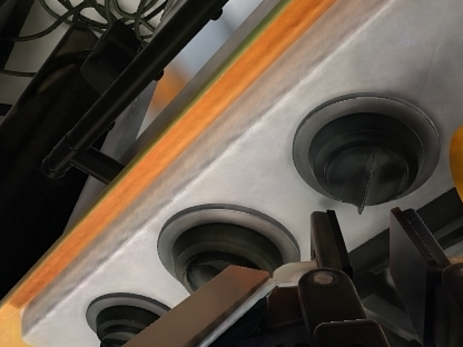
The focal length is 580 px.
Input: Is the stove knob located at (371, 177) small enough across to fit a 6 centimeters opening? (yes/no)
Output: yes
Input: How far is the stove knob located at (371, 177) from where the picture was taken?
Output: 178 millimeters
